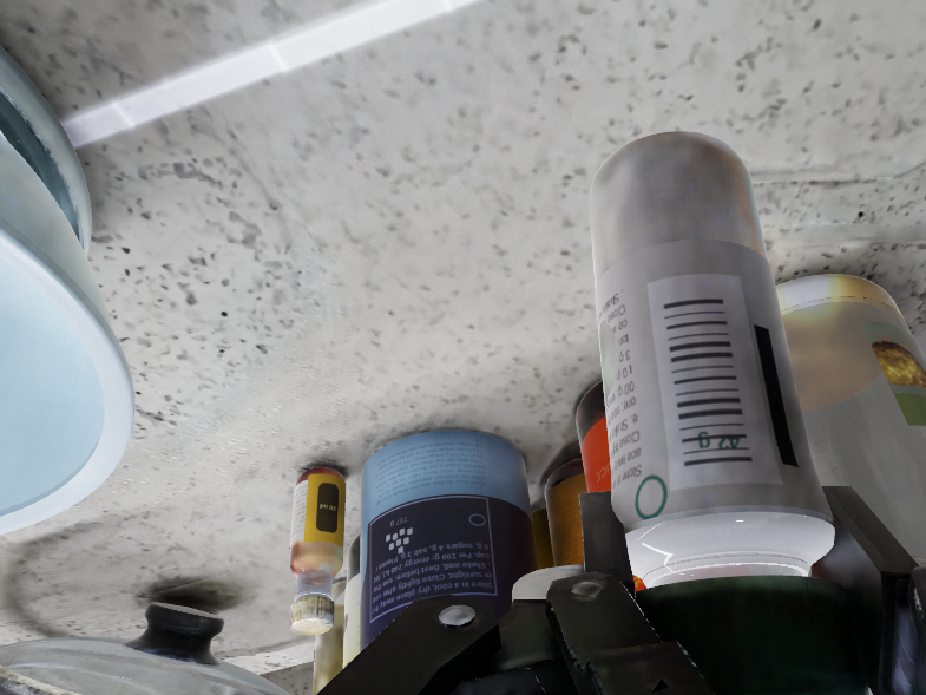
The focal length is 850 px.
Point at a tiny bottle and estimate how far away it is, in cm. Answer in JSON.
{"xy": [316, 486], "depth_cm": 40.4}
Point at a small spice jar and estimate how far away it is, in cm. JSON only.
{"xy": [675, 371], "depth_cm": 15.2}
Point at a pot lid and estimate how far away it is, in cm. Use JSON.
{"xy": [70, 688], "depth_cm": 40.5}
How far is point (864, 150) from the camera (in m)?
0.302
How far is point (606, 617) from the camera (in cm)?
11.3
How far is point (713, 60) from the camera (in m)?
0.265
